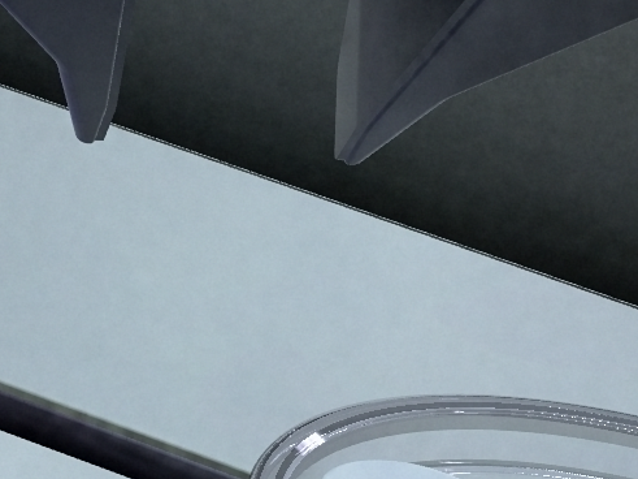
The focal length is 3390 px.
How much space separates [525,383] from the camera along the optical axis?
66.5cm

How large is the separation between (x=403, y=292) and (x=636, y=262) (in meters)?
0.081

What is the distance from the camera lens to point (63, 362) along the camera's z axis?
0.614m

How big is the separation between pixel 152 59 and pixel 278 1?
0.110ft

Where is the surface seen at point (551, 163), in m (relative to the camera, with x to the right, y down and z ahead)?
(0.052, -0.017, 0.755)

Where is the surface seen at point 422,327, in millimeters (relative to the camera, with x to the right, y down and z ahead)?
(21, 18, 679)

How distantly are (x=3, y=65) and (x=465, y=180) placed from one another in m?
0.112

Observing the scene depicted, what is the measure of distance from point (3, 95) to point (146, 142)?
0.034m

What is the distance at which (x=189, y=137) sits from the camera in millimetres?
777

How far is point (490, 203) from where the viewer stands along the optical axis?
2.499 feet

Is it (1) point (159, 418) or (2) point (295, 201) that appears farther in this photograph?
(2) point (295, 201)

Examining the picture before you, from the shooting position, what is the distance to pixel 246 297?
66.8 cm

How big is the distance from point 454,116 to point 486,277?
0.055 metres

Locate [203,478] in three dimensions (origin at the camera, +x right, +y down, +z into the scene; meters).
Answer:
(-0.020, 0.042, 0.593)

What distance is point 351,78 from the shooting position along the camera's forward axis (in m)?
0.375

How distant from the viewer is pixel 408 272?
2.318 ft

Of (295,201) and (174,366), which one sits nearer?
(174,366)

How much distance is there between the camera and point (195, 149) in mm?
777

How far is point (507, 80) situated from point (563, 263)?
43 mm

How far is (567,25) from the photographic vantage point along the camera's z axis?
0.332 m
